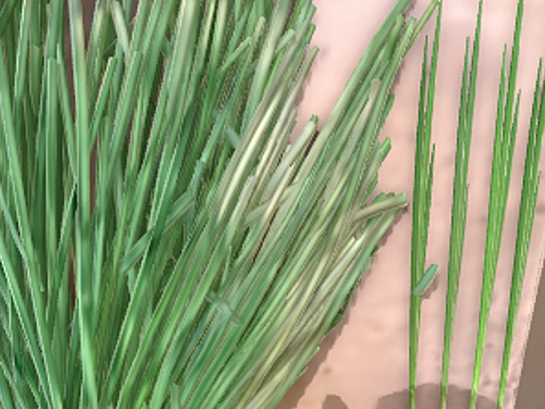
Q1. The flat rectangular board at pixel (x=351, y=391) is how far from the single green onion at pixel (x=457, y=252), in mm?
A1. 124

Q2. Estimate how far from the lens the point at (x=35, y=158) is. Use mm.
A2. 197

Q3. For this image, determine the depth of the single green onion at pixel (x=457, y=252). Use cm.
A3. 23.3

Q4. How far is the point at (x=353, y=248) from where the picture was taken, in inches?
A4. 9.1

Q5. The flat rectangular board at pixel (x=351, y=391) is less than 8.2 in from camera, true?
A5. no

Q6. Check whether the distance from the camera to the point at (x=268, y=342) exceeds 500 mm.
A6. no

